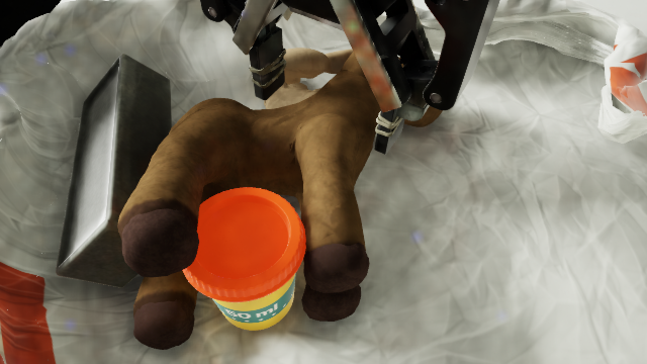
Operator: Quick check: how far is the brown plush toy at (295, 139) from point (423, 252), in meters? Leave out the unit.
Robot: 0.090
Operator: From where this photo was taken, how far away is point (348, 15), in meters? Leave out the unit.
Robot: 0.175
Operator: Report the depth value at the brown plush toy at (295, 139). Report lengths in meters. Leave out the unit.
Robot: 0.222
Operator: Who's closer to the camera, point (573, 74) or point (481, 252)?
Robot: point (481, 252)
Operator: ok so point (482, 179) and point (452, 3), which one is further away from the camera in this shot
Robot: point (482, 179)
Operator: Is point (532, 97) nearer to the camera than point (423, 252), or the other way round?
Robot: point (423, 252)
